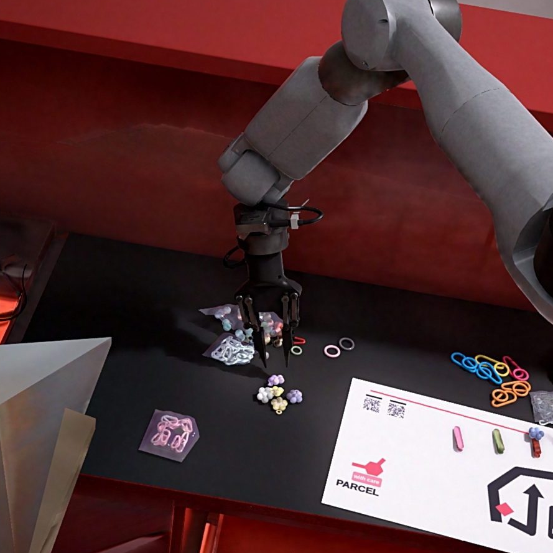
Q: Estimate depth: the beige panel near (46, 534).
a: 0.6 metres b: 0.9 metres c: 1.3 metres d: 2.0 metres
A: c
Q: What's the camera's distance to the white printed sheet near (381, 440)?
a: 13.0 metres b: 1.5 metres c: 6.4 metres d: 3.1 metres
A: b
Q: Depth of pixel (379, 394) from the viewer?
a: 0.3 metres b: 0.5 metres c: 1.6 metres d: 0.9 metres
A: c
